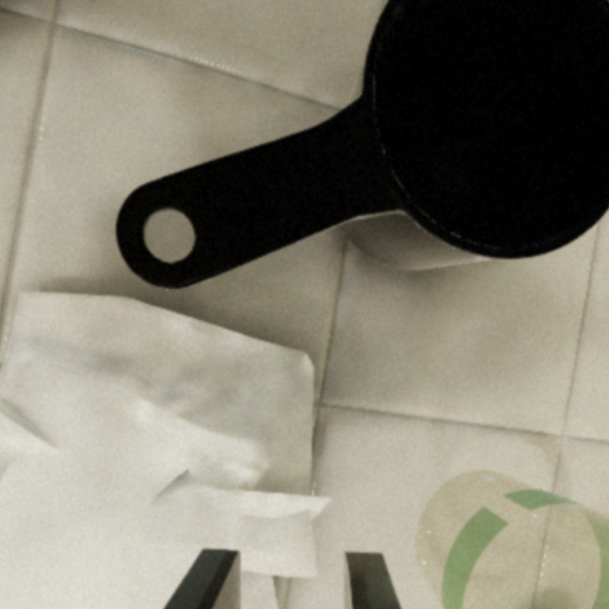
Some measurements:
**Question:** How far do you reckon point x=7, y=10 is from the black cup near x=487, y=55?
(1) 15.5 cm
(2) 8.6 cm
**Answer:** (1) 15.5 cm

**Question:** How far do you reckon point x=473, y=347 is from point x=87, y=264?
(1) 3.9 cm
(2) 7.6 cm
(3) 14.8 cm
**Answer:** (3) 14.8 cm

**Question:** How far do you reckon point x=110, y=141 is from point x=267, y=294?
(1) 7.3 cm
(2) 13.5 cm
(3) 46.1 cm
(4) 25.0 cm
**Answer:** (1) 7.3 cm

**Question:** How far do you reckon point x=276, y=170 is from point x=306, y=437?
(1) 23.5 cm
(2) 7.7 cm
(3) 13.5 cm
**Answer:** (2) 7.7 cm

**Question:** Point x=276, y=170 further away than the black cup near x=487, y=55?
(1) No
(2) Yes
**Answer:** (1) No

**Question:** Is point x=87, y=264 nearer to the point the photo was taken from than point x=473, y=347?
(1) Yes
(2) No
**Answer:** (1) Yes

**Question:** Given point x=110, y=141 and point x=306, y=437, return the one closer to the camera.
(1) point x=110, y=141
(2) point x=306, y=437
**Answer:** (2) point x=306, y=437

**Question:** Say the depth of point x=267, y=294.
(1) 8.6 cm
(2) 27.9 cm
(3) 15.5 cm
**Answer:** (3) 15.5 cm

